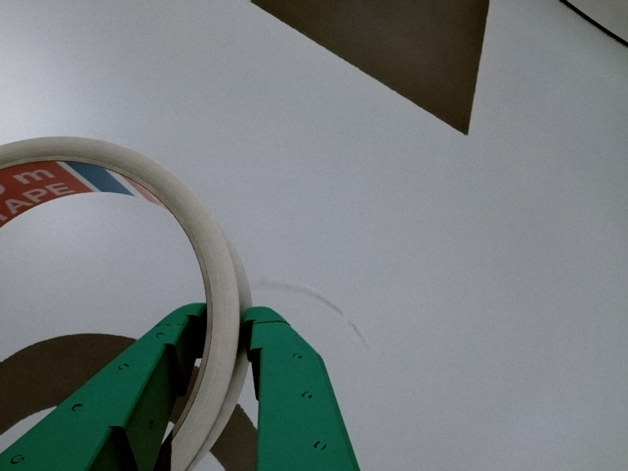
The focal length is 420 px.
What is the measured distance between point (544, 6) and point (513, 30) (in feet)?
0.271

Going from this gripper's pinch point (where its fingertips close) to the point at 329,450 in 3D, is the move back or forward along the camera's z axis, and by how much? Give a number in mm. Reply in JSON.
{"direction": "back", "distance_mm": 43}

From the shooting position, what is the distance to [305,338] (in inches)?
7.15

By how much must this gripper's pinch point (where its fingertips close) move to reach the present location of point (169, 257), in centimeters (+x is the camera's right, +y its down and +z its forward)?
(-4.8, -0.9, 7.0)

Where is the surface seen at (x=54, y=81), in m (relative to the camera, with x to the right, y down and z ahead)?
(-0.113, -0.067, 0.183)

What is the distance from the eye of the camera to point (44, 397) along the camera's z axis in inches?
5.43

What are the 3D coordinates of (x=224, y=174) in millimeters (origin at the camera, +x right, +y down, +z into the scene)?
(-42, -29, 198)

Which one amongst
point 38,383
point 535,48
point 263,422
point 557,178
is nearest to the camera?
point 263,422

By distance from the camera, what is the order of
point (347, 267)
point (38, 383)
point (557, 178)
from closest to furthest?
1. point (38, 383)
2. point (347, 267)
3. point (557, 178)

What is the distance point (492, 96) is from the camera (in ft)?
1.035

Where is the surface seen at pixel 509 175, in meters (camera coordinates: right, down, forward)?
(0.132, -0.041, 0.285)

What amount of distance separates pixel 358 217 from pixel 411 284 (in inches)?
1.72

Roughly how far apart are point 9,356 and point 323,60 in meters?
0.216

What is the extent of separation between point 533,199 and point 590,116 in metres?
0.144

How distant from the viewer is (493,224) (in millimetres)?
259

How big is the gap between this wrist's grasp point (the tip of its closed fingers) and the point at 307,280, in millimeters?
91

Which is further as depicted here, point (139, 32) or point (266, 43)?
point (266, 43)

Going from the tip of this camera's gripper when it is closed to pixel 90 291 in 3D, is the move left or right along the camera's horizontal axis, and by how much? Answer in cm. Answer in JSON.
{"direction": "left", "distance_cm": 7.1}

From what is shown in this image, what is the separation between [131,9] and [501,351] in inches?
10.24

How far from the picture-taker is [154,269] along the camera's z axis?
0.552ft

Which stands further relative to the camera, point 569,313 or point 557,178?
point 557,178

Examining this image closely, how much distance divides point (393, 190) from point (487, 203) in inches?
2.75

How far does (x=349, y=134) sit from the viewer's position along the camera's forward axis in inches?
9.49

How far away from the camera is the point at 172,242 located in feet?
0.576

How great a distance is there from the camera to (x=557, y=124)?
336 mm

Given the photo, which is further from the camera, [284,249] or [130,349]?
[284,249]

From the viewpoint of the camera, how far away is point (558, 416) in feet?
0.717
